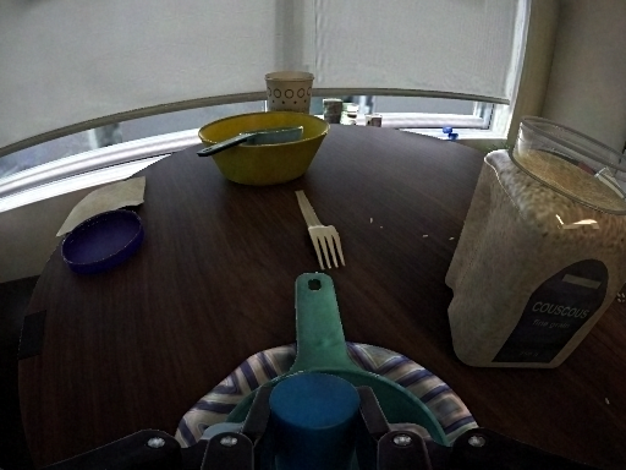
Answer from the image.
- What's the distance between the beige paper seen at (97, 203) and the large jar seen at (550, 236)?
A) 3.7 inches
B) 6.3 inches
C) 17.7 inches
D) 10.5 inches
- C
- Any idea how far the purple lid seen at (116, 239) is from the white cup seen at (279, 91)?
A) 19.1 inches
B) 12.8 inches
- B
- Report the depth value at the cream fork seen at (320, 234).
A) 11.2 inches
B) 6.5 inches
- A
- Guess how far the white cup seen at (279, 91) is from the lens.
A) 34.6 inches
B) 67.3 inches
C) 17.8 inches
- C
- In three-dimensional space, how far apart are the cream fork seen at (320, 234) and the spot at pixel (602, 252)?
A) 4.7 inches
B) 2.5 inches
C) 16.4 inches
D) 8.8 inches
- D
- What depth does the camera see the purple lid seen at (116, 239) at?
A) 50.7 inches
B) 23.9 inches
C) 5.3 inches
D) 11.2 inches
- D
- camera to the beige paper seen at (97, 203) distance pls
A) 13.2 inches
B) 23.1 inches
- A
